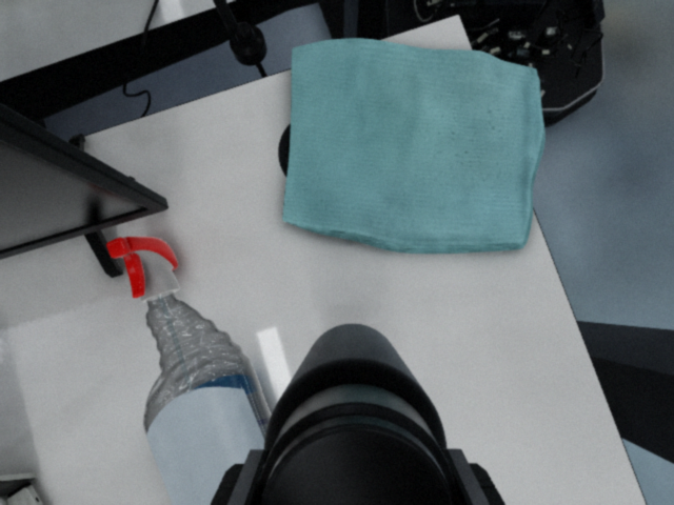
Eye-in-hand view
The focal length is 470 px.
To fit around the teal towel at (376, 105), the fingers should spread 0.25 meters.
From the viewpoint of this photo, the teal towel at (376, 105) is 0.48 meters away.
